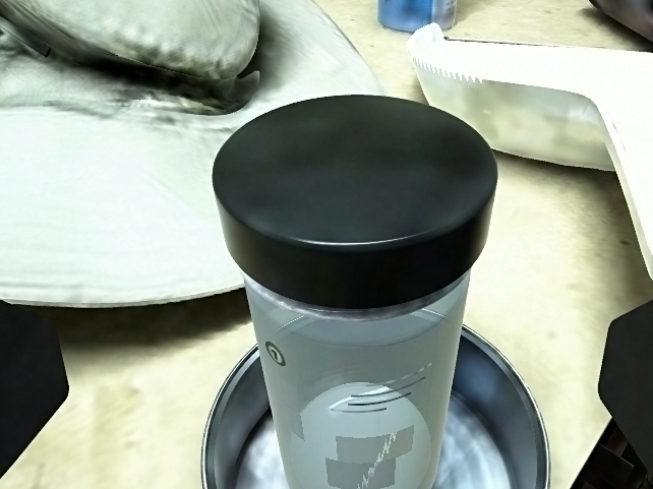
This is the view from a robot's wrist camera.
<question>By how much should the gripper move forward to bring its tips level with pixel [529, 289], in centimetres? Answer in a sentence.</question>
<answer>The forward distance from the fingertips along the gripper's axis to pixel [529, 289] is 13.7 centimetres.</answer>
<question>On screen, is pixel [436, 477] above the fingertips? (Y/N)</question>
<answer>N.</answer>
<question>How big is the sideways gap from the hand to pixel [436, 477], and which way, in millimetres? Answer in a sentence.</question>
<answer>To be in line with pixel [436, 477], the fingertips should slide 26 millimetres to the right.</answer>
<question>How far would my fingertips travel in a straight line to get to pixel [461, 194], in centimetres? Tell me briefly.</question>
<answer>Right now, pixel [461, 194] is 3.2 centimetres from the gripper tips.</answer>
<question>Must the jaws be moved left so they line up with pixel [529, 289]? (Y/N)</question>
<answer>N.</answer>
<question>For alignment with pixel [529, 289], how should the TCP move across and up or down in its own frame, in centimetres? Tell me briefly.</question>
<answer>You'd move 7.3 centimetres to the right and 5.7 centimetres down.</answer>
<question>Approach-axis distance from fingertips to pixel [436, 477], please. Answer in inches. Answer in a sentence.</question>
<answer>The forward offset of pixel [436, 477] from the gripper's fingertips along the gripper's axis is 2.4 inches.</answer>
